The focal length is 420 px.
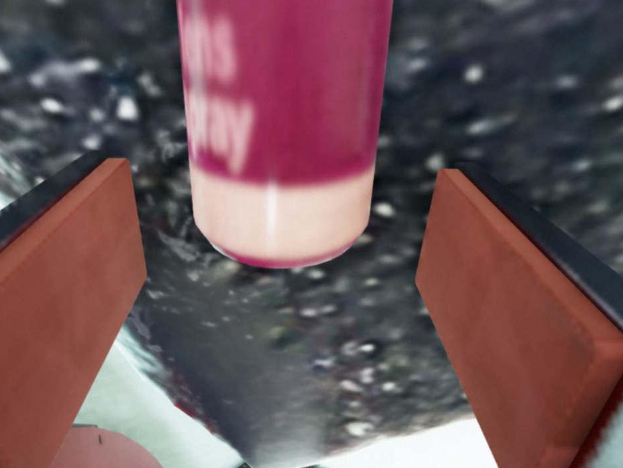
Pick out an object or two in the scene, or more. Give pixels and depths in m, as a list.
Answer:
- purple spray bottle [279,132]: 0.053 m

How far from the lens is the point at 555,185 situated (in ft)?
0.30

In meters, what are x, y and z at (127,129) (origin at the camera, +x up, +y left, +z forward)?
(0.021, 0.036, 0.082)

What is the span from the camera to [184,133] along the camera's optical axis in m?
0.08

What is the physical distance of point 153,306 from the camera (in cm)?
10.4

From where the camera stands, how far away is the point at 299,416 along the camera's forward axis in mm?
126

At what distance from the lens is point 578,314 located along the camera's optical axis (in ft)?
0.12

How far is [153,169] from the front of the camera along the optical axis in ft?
0.28

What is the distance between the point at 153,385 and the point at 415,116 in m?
0.11

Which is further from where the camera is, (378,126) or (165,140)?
(165,140)

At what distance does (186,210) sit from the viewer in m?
0.09

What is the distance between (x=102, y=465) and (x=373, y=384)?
4.09 inches

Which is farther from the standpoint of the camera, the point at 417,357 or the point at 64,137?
the point at 417,357

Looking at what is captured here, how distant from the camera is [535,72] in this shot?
0.08 m

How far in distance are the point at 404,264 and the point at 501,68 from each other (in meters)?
0.05

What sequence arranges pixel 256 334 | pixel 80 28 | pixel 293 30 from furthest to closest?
pixel 256 334 → pixel 80 28 → pixel 293 30

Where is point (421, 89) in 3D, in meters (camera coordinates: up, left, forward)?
(0.028, -0.021, 0.081)

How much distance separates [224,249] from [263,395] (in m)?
0.07
